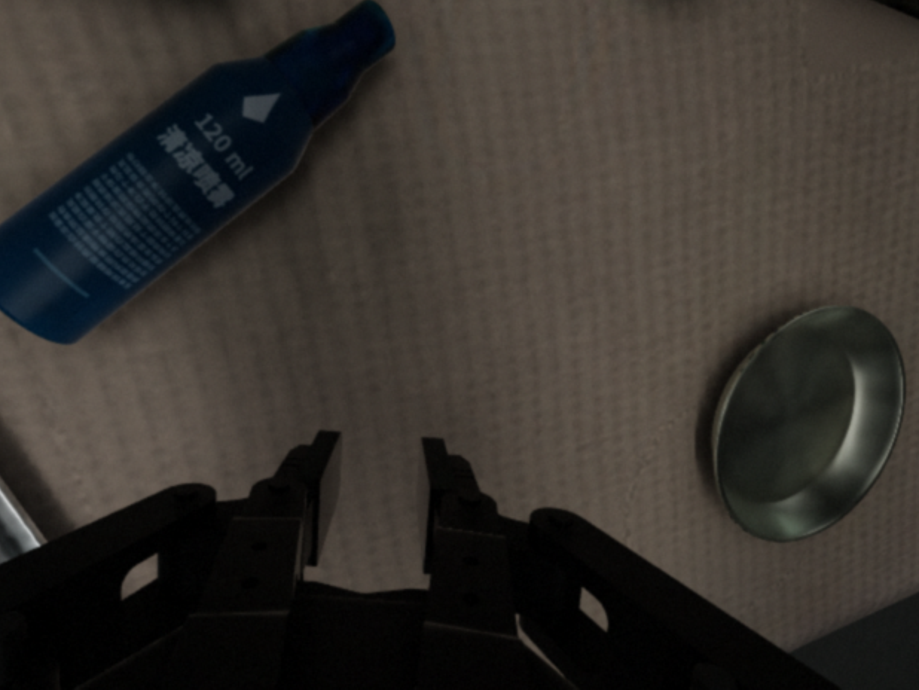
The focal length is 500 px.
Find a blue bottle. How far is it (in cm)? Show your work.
Position in the image: (179, 167)
Edge pixels: (1, 310), (293, 90)
Apparent span = √((293 - 1)² + (310 - 90)²) = 366 px
Real span ≈ 11.1 cm
Depth = focal length · real span / apparent span = 500 · 11.1 / 366 = 15.2 cm
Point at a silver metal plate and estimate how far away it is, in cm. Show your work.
Position in the image: (815, 434)
Edge pixels: (751, 535), (863, 309)
Apparent span = √((863 - 751)² + (535 - 309)²) = 252 px
Real span ≈ 14.0 cm
Depth = focal length · real span / apparent span = 500 · 14.0 / 252 = 27.8 cm
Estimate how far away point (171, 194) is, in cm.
15.4
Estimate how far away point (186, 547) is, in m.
0.100
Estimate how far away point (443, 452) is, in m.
0.139
